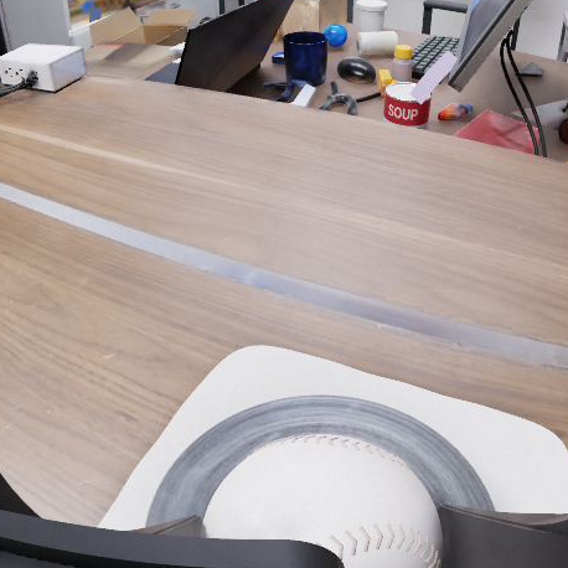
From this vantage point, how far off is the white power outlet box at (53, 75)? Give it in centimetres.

Somewhere near 61.2 centimetres.

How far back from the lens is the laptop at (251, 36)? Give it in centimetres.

Maybe 76.6 centimetres.

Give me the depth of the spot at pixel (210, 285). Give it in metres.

About 0.361 metres from the camera.

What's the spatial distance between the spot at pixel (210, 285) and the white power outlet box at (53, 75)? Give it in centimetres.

That's roughly 46.4 centimetres.

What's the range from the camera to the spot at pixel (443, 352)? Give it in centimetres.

I'd say 30.9 centimetres.

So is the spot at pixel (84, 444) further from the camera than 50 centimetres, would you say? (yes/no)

No.

